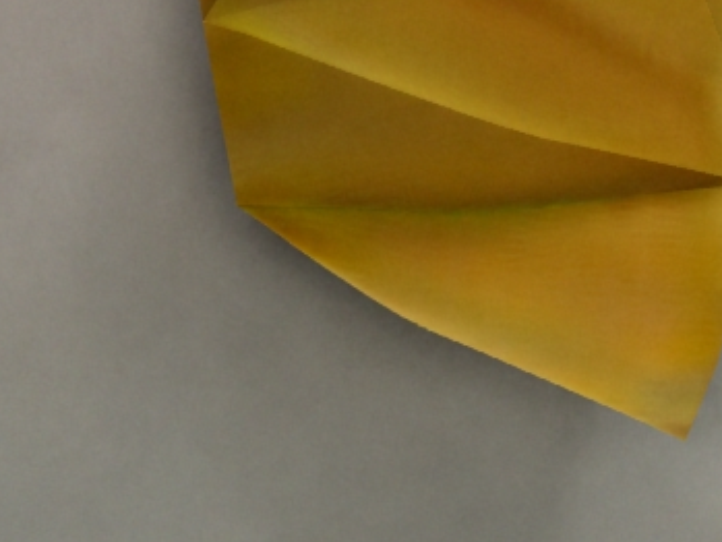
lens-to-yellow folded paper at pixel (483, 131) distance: 131 mm
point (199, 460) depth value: 168 mm
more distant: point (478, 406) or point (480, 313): point (478, 406)
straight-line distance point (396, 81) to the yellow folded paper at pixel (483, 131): 9 mm
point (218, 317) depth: 165 mm
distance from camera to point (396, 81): 132 mm
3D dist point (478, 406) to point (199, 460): 33 mm
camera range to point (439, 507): 168 mm
